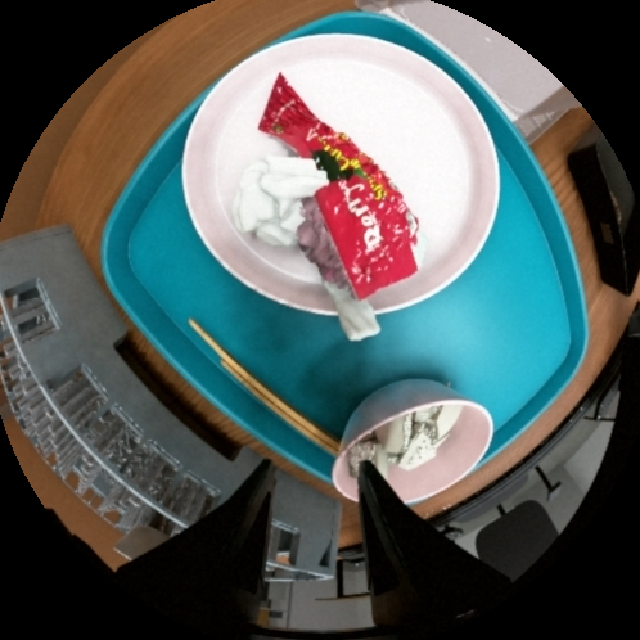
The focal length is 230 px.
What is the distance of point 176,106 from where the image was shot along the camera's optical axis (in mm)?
99

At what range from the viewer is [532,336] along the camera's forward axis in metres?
0.147

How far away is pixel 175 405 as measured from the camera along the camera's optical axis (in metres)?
0.175

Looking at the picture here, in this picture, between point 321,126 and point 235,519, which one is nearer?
point 235,519

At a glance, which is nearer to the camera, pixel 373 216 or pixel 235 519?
pixel 235 519

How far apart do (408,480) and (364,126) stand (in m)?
0.270

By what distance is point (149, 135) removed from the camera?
106 mm

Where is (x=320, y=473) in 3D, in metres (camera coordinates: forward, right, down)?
(0.171, 0.000, 0.134)

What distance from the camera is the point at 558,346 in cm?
15.0

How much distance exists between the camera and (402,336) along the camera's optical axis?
0.149m

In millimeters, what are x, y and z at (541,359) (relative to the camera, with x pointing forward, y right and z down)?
(154, 223, 40)

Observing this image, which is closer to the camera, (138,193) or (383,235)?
(383,235)

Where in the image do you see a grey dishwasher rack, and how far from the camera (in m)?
(66, 311), 0.104 m

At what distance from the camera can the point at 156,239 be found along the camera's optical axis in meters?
0.131

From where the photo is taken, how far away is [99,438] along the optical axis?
114 millimetres

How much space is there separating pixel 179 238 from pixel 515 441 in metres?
0.419

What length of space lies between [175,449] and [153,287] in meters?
0.124

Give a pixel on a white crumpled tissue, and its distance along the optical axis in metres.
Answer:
(275,181), 0.082 metres

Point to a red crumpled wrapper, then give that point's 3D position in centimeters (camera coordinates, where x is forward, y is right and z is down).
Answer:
(360, 207), at (8.3, 1.6, -4.4)

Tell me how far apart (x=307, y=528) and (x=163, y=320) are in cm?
23.2
